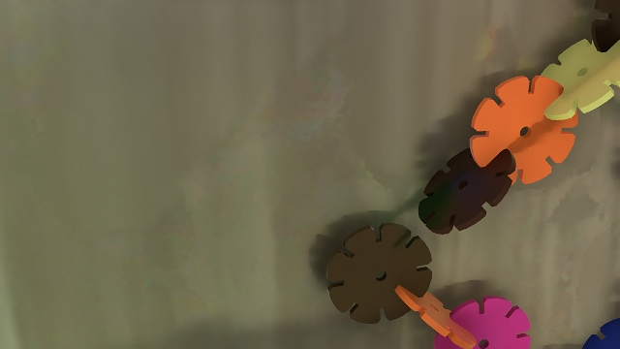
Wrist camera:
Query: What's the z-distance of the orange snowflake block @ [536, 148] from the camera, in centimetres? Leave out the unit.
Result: 20.7
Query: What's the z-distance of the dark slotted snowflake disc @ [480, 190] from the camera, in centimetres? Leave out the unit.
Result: 20.0
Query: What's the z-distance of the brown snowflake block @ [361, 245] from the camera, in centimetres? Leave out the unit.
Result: 20.7
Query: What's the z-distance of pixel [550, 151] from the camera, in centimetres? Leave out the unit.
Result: 20.8
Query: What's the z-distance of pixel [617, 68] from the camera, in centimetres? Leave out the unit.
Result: 19.2
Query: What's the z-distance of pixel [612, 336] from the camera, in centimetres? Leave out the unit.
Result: 25.0
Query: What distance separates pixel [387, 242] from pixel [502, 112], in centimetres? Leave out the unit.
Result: 4.9
